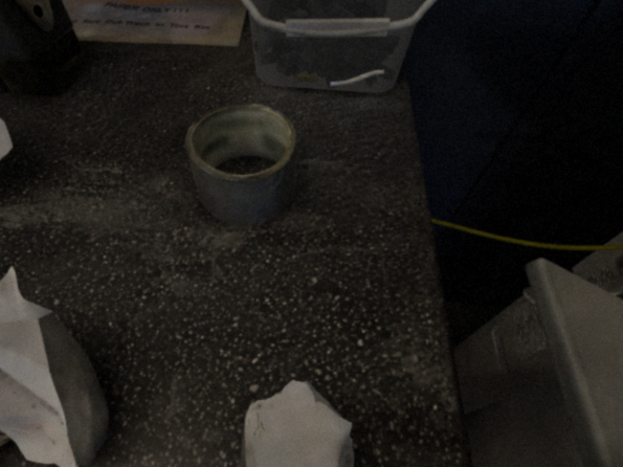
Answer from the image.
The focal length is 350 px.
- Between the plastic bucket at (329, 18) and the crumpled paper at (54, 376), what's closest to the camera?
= crumpled paper
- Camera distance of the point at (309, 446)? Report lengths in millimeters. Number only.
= 141
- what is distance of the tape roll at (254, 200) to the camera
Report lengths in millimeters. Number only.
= 251
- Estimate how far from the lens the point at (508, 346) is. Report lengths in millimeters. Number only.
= 725
